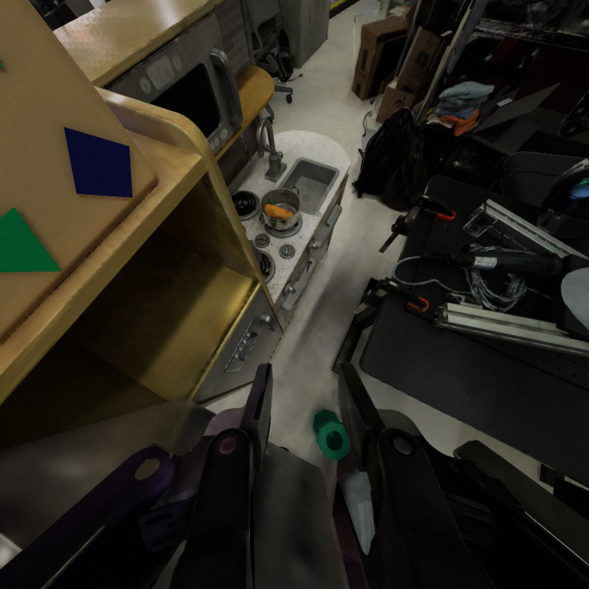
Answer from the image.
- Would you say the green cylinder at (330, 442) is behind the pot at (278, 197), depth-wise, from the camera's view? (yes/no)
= yes
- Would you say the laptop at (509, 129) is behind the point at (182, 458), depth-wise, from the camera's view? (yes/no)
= yes
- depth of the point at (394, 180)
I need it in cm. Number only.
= 122.3
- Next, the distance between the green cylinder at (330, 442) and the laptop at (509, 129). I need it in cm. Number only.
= 178.4
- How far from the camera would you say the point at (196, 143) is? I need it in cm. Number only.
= 14.6
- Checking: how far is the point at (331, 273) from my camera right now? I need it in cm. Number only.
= 122.9
